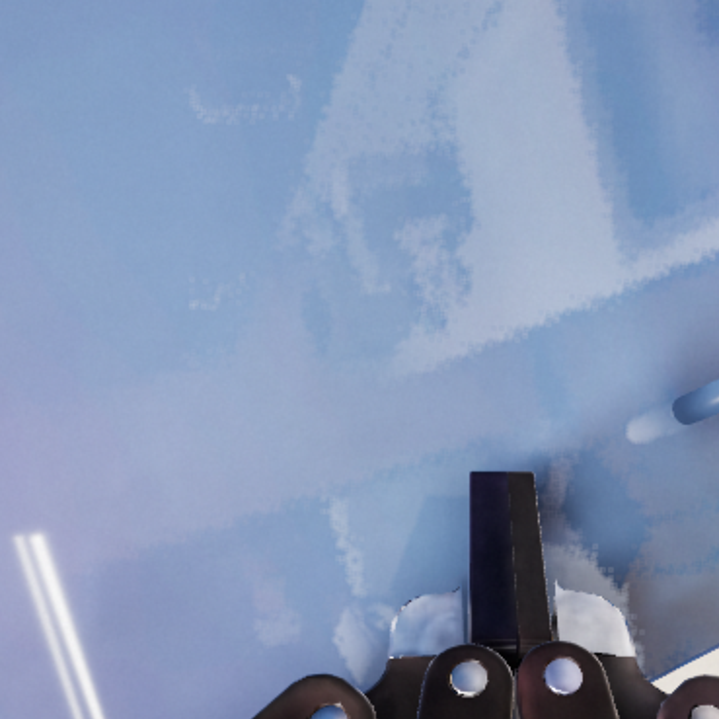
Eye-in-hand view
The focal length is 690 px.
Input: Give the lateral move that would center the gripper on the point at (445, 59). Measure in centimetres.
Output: Looks like 1 centimetre to the left.
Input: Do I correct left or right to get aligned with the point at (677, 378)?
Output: The answer is right.
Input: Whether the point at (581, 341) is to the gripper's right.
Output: Yes
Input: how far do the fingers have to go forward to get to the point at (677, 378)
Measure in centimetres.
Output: That'd be 4 centimetres.
